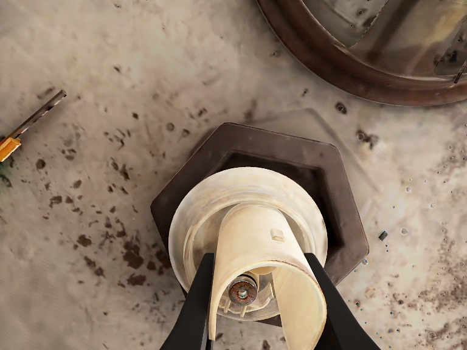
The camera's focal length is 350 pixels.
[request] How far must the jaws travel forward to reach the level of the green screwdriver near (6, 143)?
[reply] Looks like 8.9 centimeters.
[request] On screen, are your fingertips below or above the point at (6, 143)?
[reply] In the picture, the fingertips are below the point at (6, 143).
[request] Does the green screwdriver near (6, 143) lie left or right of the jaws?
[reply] left
